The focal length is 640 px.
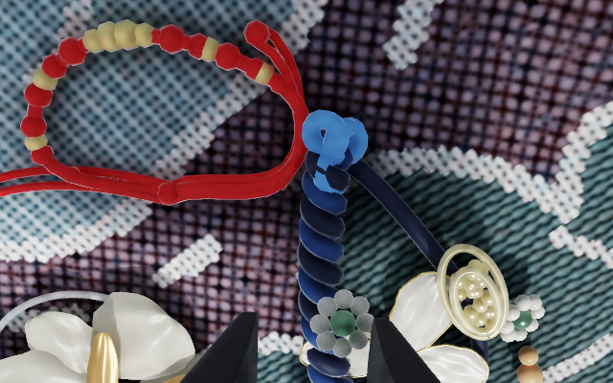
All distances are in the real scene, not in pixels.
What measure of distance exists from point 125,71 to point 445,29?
0.064 m

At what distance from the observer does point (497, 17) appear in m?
0.122

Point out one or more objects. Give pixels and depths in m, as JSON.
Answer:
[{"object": "blue twisted cord", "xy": [315, 224], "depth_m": 0.128}, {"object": "red cord bracelet", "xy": [91, 177], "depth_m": 0.133}, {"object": "charm strand", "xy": [518, 317], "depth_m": 0.134}]

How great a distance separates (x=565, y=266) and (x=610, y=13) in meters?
0.055

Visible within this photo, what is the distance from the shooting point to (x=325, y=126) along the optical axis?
123mm

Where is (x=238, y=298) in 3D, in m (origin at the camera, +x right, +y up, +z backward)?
(-0.016, -0.025, -0.149)

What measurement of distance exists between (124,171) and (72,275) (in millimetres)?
31

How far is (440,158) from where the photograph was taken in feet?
0.438

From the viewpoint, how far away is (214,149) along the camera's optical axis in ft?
0.443

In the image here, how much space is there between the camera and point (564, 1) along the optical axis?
119mm

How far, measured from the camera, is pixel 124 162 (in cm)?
13.6

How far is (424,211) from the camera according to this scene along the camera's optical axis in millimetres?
138

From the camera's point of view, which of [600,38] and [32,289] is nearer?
[600,38]

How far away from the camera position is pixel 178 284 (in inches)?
5.83

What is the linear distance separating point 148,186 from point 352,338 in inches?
2.08

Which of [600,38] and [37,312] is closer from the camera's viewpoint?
[600,38]

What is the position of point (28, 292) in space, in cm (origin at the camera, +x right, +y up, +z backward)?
(-6.5, -2.4, -15.0)
